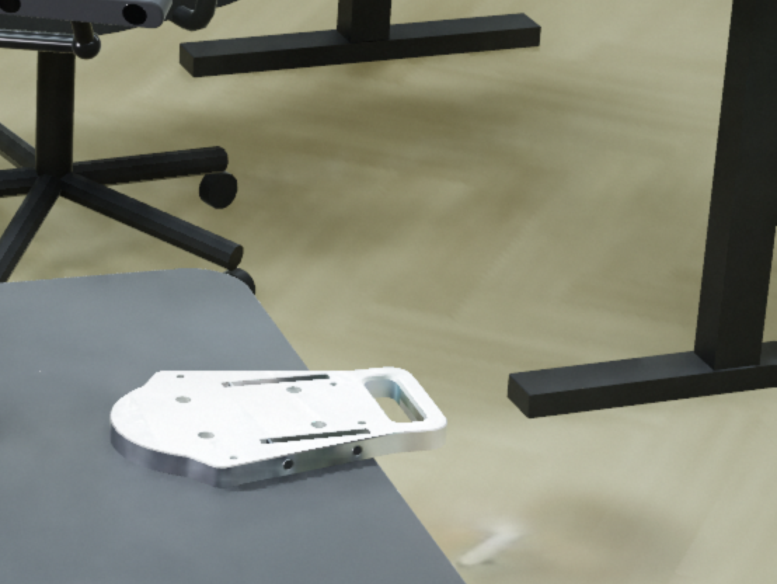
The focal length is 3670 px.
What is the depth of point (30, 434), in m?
3.103
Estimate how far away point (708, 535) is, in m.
4.590
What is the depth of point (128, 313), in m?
3.332
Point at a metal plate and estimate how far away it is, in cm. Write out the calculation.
Position in the image: (184, 420)
Edge pixels: (109, 430), (447, 426)
Apparent size = sqrt((447 - 109)**2 + (430 - 426)**2) = 338 px
True size ~ 28.7 cm
Distance = focal length * true size / apparent size = 3670 * 28.7 / 338 = 311.6 cm
